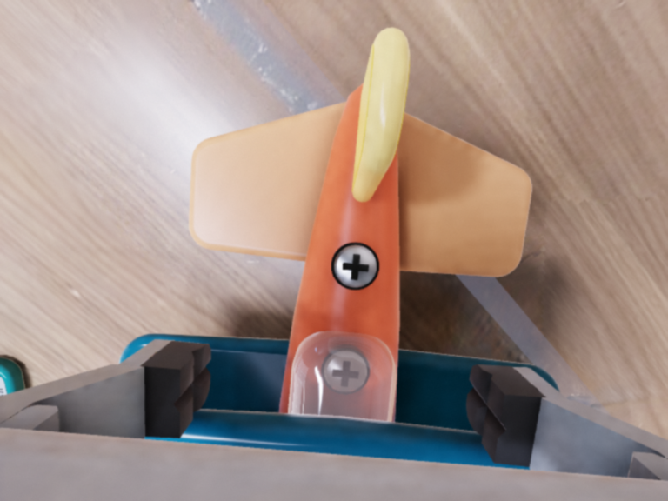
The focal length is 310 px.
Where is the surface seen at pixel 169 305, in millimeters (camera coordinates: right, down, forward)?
(-129, 43, 242)

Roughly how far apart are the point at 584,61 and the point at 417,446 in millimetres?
235

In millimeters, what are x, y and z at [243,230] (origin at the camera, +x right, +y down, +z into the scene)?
(-36, -8, 124)

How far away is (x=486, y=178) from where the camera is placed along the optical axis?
0.120m

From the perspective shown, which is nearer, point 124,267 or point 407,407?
point 407,407

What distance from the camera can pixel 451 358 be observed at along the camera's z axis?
0.563ft

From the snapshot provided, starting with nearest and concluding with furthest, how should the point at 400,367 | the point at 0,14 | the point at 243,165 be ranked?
the point at 243,165
the point at 400,367
the point at 0,14

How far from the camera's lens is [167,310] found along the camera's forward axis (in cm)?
24.3

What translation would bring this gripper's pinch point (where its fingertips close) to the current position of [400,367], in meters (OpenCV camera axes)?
(0.035, 0.027, 0.078)

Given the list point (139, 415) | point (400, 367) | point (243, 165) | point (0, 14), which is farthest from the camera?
point (0, 14)

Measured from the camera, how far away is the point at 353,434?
0.320 ft

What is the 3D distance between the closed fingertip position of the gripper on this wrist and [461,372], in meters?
0.108

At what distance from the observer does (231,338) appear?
0.570 ft

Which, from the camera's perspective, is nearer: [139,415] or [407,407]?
[139,415]

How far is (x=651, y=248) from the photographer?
21.8cm

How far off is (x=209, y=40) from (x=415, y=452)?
238mm

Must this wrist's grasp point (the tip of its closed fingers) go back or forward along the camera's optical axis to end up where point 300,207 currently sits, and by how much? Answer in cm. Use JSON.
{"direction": "forward", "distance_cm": 3.1}

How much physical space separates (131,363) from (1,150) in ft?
0.821

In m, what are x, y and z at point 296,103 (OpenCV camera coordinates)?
(-0.024, -0.095, 0.200)

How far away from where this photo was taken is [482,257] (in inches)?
4.86

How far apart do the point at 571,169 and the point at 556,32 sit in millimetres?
83

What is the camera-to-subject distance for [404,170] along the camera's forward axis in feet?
0.395

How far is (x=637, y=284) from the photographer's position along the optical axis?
226mm

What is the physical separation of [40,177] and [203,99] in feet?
0.433

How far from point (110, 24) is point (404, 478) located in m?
0.270

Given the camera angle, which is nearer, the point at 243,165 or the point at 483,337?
the point at 243,165

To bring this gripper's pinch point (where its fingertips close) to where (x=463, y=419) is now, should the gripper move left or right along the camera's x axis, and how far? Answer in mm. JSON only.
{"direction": "right", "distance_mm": 70}
